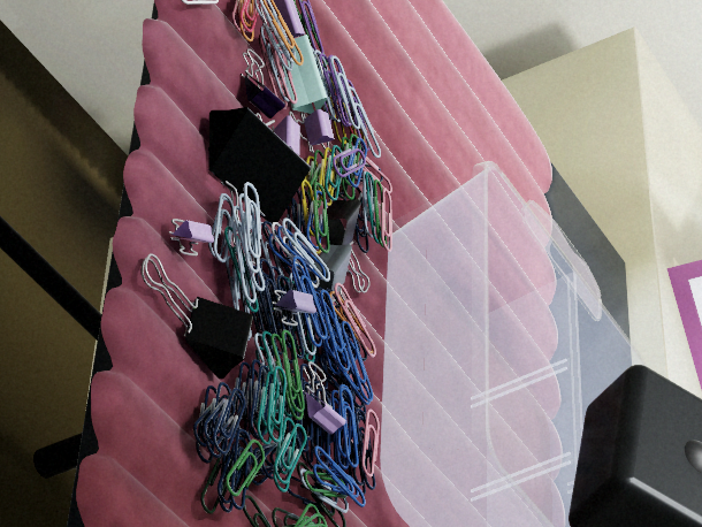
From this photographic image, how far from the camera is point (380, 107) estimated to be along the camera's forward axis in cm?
83.4

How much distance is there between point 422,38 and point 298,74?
0.159m

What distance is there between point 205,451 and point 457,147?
30.7 cm

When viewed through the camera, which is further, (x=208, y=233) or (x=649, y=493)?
(x=208, y=233)

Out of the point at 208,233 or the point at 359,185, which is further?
the point at 359,185

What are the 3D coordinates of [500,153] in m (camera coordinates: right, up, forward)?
(0.068, 0.050, 0.943)

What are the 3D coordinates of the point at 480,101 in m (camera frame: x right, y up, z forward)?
(0.059, 0.074, 0.949)

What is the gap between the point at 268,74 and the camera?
746mm

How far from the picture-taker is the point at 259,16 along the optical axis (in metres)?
0.761

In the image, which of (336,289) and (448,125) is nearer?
(336,289)

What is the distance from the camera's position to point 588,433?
0.490 meters

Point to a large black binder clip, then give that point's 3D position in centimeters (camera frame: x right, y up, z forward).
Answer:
[253,161], at (-3.2, 3.4, 69.3)

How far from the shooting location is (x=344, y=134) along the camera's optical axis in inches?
30.95

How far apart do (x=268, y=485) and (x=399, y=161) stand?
227 millimetres

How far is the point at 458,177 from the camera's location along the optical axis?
0.892 m

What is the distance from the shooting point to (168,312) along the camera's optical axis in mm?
632

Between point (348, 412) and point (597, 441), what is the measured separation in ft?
0.702

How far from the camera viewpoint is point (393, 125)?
83.9 cm
